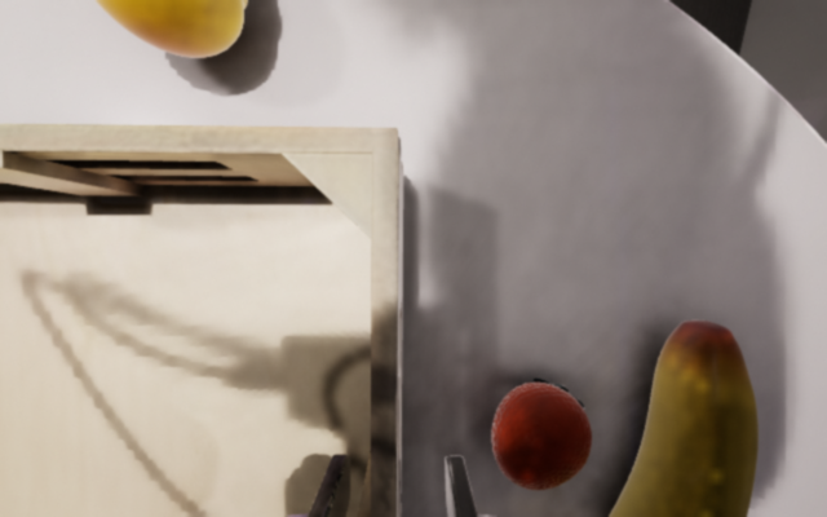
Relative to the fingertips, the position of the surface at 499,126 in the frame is higher.
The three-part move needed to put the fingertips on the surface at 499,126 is 5.0 centimeters right, 16.0 centimeters up and 2.2 centimeters forward.
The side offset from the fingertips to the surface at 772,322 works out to 19.2 centimeters right.
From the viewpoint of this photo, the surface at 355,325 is 14.1 centimeters away.
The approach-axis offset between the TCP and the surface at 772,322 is 2.3 centimeters.
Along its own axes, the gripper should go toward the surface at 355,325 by 2.1 centimeters left and 6.1 centimeters up.
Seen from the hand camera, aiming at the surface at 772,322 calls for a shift up.
